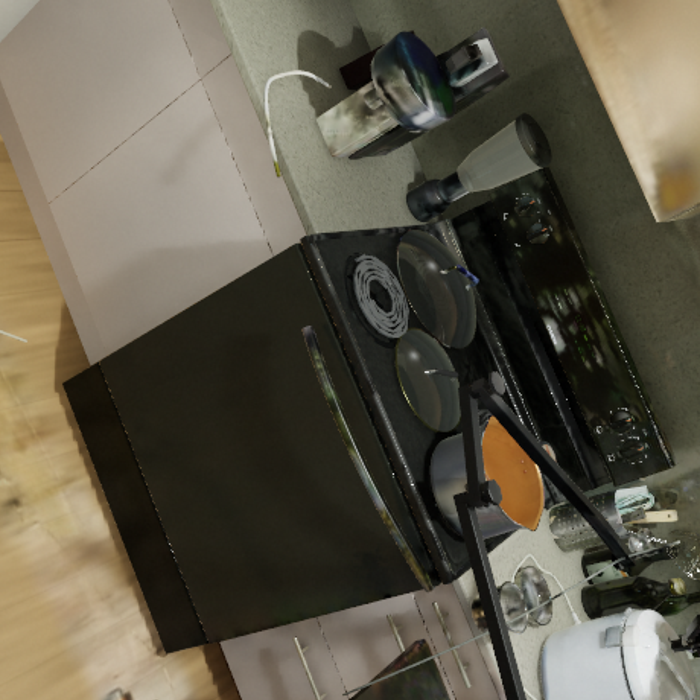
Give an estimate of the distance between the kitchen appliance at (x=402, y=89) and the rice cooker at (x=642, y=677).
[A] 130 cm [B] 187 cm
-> A
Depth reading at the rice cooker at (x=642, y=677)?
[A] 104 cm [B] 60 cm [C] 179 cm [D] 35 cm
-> C
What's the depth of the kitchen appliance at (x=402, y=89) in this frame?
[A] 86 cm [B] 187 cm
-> B
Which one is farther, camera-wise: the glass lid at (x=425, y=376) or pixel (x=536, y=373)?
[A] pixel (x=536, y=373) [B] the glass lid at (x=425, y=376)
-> A
